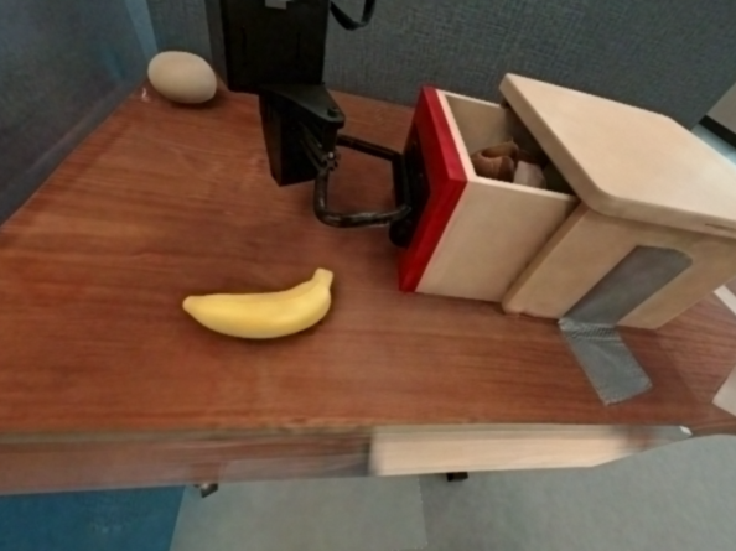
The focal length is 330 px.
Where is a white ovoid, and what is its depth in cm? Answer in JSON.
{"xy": [177, 72], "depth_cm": 28.0}
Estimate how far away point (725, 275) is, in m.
0.208
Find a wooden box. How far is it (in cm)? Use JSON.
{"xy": [689, 190], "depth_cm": 17.3}
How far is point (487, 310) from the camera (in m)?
0.228
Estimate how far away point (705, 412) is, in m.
0.213
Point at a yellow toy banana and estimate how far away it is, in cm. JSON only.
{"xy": [290, 311], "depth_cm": 16.7}
